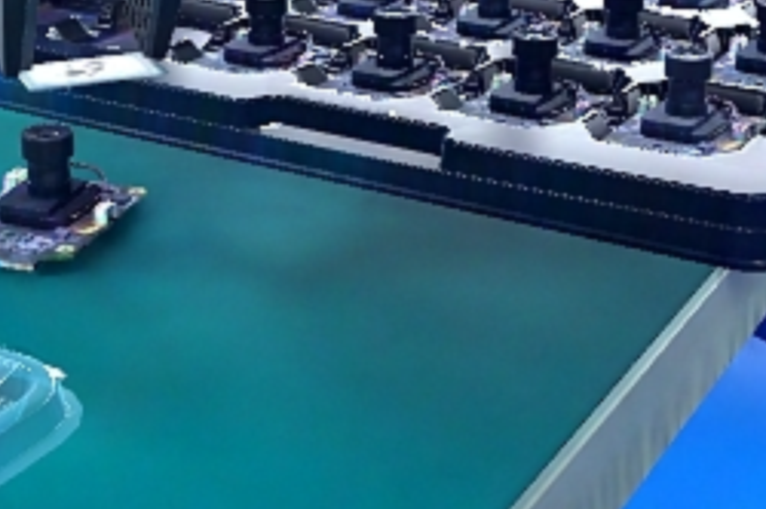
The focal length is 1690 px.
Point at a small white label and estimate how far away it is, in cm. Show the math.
Position in the image: (87, 68)
Edge pixels: (21, 79), (159, 62)
Span in pixels = sqrt((159 - 21)**2 + (79 - 62)**2) = 139 px
Real span ~ 3.8 cm
Depth = focal length * real span / span in pixels = 1690 * 3.8 / 139 = 46.2 cm
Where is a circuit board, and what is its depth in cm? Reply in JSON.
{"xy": [32, 231], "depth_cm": 45.7}
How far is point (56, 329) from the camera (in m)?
0.41
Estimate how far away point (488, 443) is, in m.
0.36
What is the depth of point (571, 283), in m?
0.44
